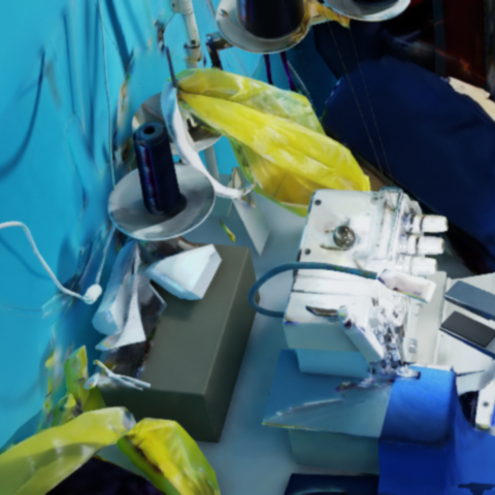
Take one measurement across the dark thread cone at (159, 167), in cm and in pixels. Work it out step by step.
Real size ≈ 3.9 cm
Endpoints: (138, 171), (174, 165)
Apparent size = √((174 - 138)² + (171 - 165)²) = 36 px
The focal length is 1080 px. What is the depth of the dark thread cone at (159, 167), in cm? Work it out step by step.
Distance = focal length · real size / apparent size = 1080 · 3.9 / 36 = 117.0 cm
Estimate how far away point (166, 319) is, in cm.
120.4
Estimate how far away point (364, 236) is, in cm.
113.4
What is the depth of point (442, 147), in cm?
142.1
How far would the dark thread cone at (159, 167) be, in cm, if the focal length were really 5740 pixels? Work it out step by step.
Distance = focal length · real size / apparent size = 5740 · 3.9 / 36 = 621.8 cm
